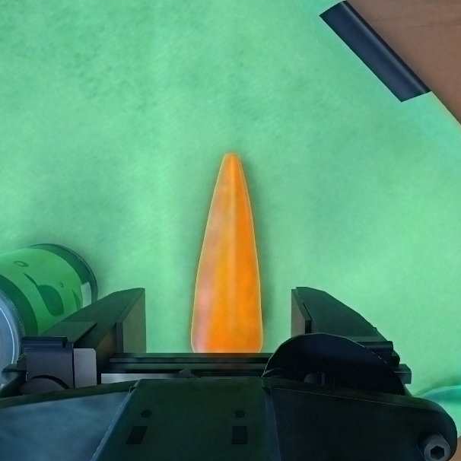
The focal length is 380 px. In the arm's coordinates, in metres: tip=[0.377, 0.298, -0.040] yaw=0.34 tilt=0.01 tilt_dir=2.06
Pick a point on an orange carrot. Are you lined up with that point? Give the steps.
Orange carrot: at (223, 271)
Where the gripper would land: (220, 311)
Gap right in the picture ≈ 0.001 m
Gap up in the picture ≈ 0.015 m
Picture right, in the arm's axes = (cos(yaw), sin(yaw)) = (cos(0.34), sin(0.34)) = (0.943, 0.333)
Picture up, in the arm's axes = (-sin(yaw), cos(yaw)) = (-0.333, 0.943)
Move = gap right * picture right + gap up * picture up = 0.001 * (0.943, 0.333) + 0.015 * (-0.333, 0.943) = (-0.004, 0.014) m
New position = tip + move = (0.377, 0.298) + (-0.004, 0.014) = (0.373, 0.312) m
Length of the move = sqrt((-0.004)^2 + 0.014^2) = 0.015 m
Lined up (within 0.02 m)? 0.015 < 0.02, so yes
